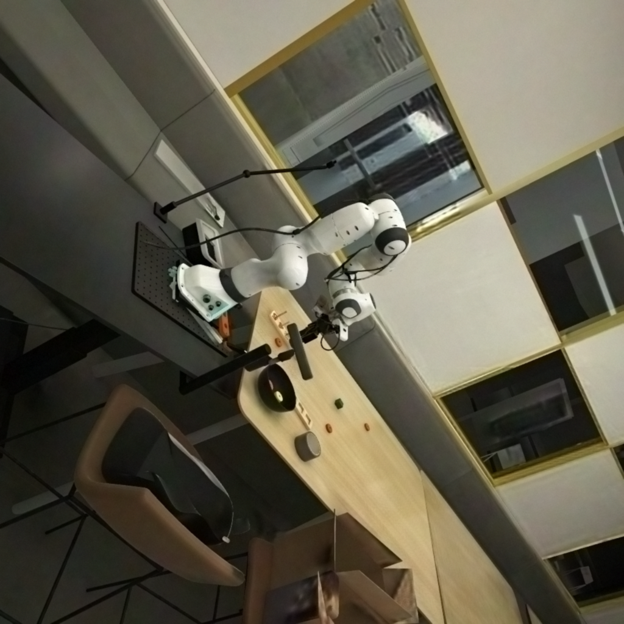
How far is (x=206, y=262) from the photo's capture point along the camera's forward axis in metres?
2.078

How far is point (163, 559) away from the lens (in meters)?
1.396

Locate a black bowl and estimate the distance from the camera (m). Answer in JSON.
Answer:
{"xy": [274, 376], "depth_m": 1.963}

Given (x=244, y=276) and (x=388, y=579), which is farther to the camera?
(x=388, y=579)

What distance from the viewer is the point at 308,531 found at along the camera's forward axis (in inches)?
78.42

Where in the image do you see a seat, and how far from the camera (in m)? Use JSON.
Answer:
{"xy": [134, 528], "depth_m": 1.317}

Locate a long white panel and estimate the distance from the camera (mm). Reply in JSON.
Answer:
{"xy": [165, 155], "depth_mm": 2567}

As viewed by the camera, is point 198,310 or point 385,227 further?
point 198,310

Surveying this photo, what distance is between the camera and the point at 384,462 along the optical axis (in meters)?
2.674

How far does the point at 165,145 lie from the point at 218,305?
1121 mm

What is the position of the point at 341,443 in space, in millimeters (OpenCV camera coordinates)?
(119, 532, 2310)

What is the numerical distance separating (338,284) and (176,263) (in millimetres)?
581

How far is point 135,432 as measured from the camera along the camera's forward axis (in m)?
1.490

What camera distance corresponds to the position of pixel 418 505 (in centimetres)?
285.6

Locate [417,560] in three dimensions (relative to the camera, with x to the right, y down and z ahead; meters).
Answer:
(0.458, 1.083, 2.492)

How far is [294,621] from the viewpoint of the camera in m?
1.717

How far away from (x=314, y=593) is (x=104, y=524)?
2.250 feet

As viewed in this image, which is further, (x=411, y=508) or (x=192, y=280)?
(x=411, y=508)

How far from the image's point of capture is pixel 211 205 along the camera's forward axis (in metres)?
2.790

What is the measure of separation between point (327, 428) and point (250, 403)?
21.00 inches
